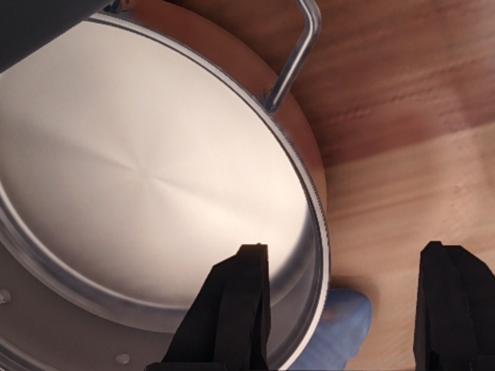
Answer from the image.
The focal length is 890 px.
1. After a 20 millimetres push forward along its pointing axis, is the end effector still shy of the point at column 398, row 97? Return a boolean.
true
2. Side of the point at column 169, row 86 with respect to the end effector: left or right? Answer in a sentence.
The lateral correction needed for the point at column 169, row 86 is to the left.
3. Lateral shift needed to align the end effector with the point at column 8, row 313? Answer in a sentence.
The lateral offset of the point at column 8, row 313 from the gripper fingertips is 80 millimetres to the left.
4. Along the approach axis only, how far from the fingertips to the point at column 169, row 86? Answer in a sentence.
In the pointing direction, the distance still to close between the jaws and the point at column 169, row 86 is 41 millimetres.
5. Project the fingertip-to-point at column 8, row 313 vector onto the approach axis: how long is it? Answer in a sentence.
Measured along the approach axis, the fingertips are short of the point at column 8, row 313 by 31 millimetres.
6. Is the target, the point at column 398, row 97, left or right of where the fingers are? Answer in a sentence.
Compared with the jaws, the point at column 398, row 97 is off to the right.
